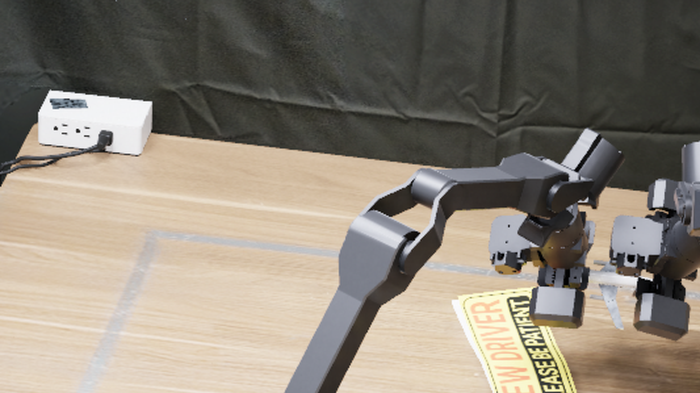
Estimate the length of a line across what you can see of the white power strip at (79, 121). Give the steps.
Physical span ~ 15.2 cm
Endpoints: (38, 117), (150, 130)
Span in the image = sqrt((150 - 38)**2 + (130 - 117)**2) = 113 px
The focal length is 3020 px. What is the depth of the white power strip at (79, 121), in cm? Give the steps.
Depth = focal length * physical span / span in the image = 3020 * 15.2 / 113 = 406.2 cm
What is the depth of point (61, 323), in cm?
363.7
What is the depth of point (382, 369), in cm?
359.5
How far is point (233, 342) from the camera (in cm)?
362.6
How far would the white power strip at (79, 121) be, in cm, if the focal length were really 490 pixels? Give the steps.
Depth = focal length * physical span / span in the image = 490 * 15.2 / 113 = 65.9 cm
